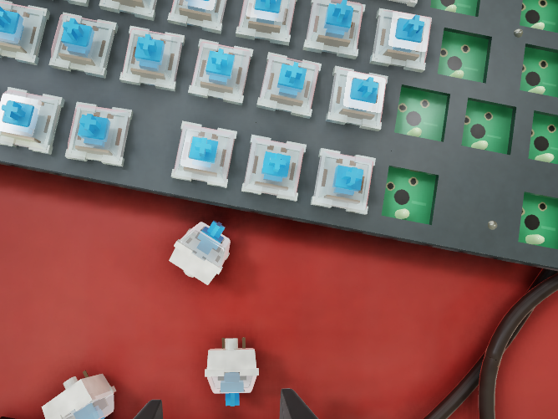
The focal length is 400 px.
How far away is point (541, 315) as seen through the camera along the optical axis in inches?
5.44

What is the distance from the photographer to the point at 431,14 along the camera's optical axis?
0.119 metres

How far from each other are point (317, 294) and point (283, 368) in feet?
0.084

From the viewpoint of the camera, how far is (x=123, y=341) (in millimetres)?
121

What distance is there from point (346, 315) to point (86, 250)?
0.085m

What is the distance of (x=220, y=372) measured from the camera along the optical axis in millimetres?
109

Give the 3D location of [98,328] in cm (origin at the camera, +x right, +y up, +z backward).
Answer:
(-5.7, -3.7, -12.0)

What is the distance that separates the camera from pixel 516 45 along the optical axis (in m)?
0.122

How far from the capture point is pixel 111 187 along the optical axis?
0.402ft

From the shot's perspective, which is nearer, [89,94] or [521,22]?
[89,94]

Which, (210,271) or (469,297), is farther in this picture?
(469,297)

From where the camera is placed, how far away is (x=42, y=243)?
119 mm

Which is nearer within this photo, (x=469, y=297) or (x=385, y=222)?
(x=385, y=222)

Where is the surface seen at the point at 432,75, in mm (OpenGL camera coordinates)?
(42, 38, -117)

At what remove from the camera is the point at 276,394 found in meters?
0.126

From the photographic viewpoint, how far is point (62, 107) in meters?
0.102

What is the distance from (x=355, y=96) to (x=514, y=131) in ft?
0.157

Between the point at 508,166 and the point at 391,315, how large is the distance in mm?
55

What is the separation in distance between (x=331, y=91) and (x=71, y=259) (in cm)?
9.4

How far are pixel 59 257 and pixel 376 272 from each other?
10.1cm

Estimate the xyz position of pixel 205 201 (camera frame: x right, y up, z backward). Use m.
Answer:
(-0.020, 0.002, -0.105)
